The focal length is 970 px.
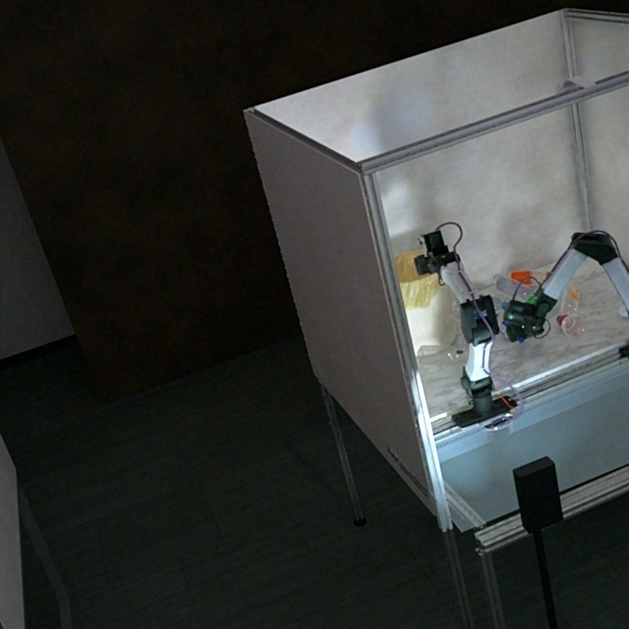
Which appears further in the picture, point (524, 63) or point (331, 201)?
point (524, 63)

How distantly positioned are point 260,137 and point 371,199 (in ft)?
3.043

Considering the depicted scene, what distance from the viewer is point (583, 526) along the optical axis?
3.631 metres

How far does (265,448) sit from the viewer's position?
4642mm

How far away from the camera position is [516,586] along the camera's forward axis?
11.265ft

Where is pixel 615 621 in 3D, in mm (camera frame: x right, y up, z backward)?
(987, -1005, -3188)

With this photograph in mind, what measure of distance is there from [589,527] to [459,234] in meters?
1.198

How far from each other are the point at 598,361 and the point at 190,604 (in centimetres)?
180.6

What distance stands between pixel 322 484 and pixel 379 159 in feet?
7.413

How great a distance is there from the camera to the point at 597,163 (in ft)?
12.058

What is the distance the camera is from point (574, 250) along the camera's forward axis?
3005mm

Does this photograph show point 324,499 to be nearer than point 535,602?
No

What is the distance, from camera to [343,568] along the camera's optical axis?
3738mm

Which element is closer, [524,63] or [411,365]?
[411,365]

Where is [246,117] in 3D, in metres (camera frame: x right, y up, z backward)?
(-0.229, 0.659, -3.255)

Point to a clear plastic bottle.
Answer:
(429, 356)

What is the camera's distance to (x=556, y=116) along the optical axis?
3.658 meters

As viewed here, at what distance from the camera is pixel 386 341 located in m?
2.603
